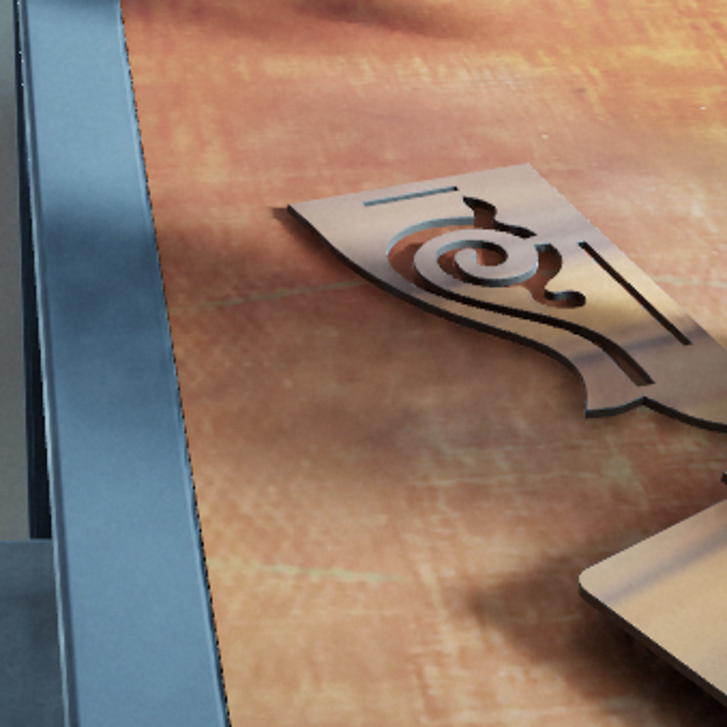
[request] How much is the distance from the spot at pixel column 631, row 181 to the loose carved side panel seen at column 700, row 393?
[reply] Straight line: 130 mm.
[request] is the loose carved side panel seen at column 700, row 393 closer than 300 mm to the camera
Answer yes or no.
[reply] No.
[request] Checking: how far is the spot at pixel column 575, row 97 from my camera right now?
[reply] 822 mm from the camera.
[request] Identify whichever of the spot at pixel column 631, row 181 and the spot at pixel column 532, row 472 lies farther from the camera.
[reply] That would be the spot at pixel column 631, row 181.
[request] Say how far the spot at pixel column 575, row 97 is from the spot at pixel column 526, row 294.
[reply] Close to 143 mm.
